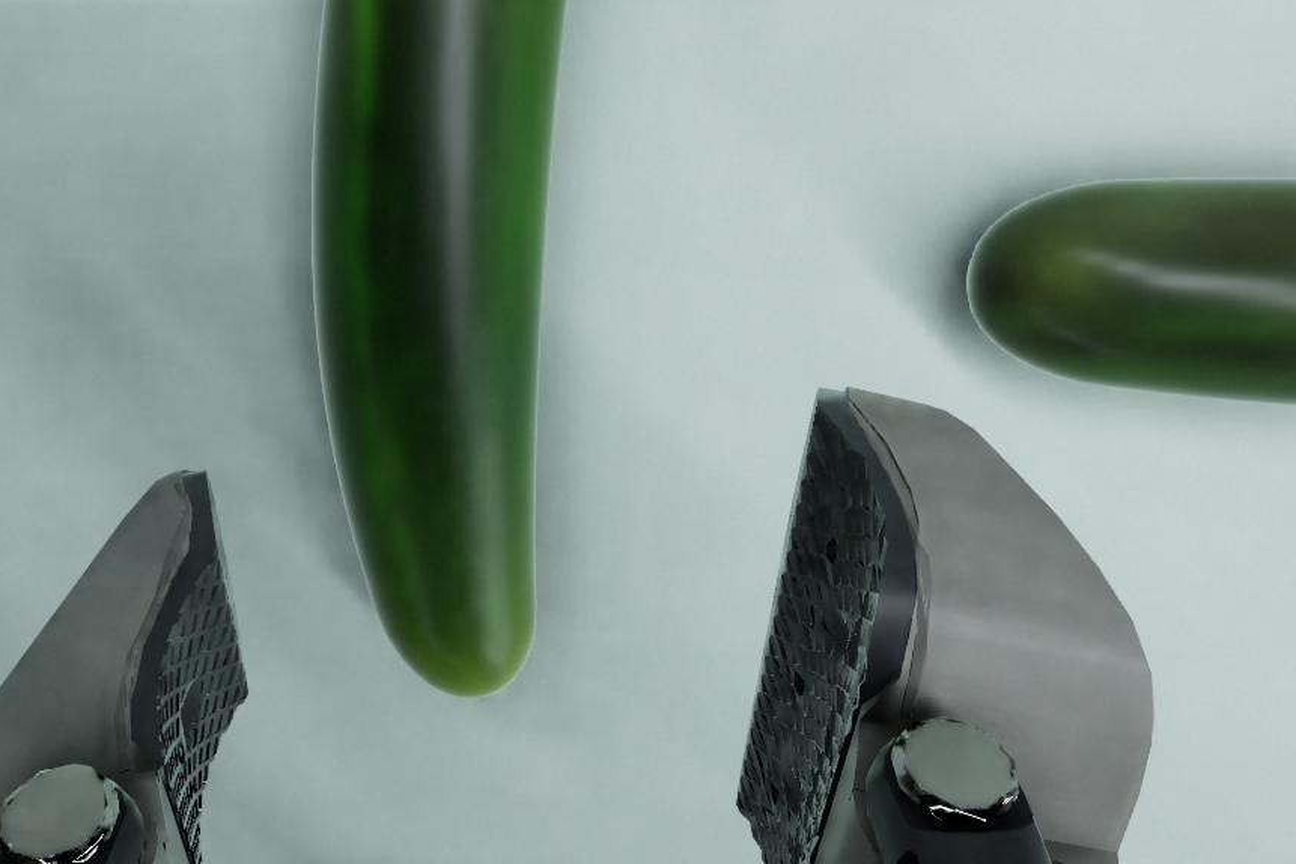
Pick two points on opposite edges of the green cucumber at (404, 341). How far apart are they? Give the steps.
Actual size ≈ 3.4 cm
Opposite edges: (316, 337), (540, 349)
Size in the image = √((540 - 316)² + (349 - 337)²) = 224 px
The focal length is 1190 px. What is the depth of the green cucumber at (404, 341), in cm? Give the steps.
Depth = focal length × actual size / size in the image = 1190 × 3.4 / 224 = 18.1 cm
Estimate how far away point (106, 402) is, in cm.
22.4
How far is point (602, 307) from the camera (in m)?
0.205
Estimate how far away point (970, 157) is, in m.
0.189
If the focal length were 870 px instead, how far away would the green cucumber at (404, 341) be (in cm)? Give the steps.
Depth = focal length × actual size / size in the image = 870 × 3.4 / 224 = 13.2 cm
